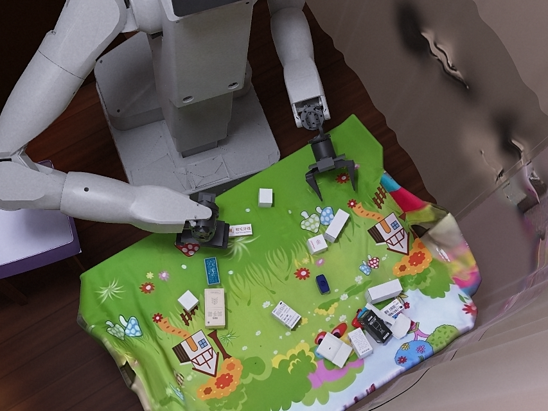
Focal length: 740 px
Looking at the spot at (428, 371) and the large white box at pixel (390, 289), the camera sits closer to the spot at (428, 371).
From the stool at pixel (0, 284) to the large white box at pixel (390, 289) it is 1.13 m.
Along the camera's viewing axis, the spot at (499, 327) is 1.60 m out.
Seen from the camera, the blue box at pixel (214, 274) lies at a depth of 1.95 m.
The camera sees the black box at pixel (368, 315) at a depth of 1.92 m.
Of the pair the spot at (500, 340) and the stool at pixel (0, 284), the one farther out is the stool at pixel (0, 284).
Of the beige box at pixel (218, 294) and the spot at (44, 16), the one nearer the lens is the beige box at pixel (218, 294).
